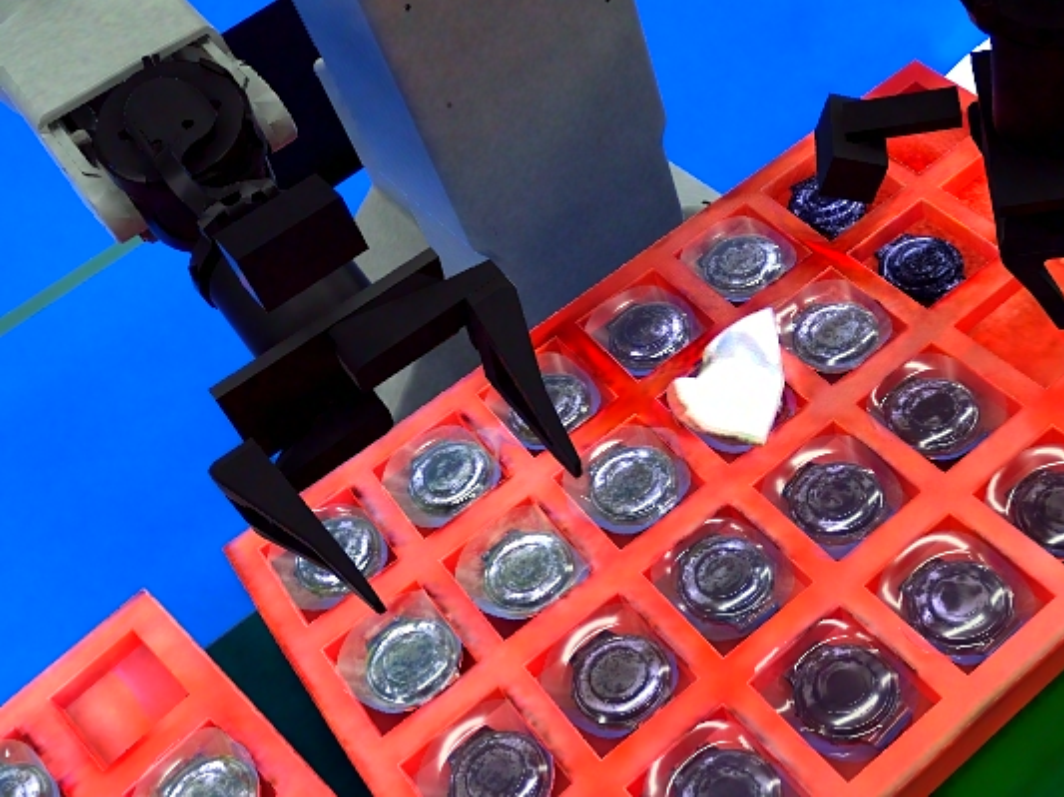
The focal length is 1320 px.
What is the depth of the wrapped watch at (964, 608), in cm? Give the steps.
Physical size ≈ 6.3 cm
Edges: (910, 547), (999, 647)
Size in pixels = √((999 - 910)² + (647 - 547)²) = 134 px
Distance = focal length · physical size / size in pixels = 1320 · 6.3 / 134 = 62.1 cm
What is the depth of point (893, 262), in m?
0.741
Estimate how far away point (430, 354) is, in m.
1.235
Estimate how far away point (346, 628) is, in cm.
66.0
